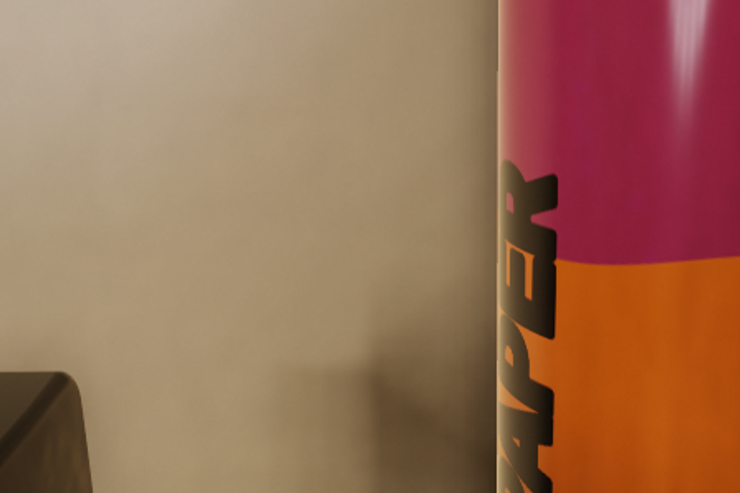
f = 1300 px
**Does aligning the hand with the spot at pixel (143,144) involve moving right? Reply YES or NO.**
NO

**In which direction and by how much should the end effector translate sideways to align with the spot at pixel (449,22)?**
left by 1 centimeter

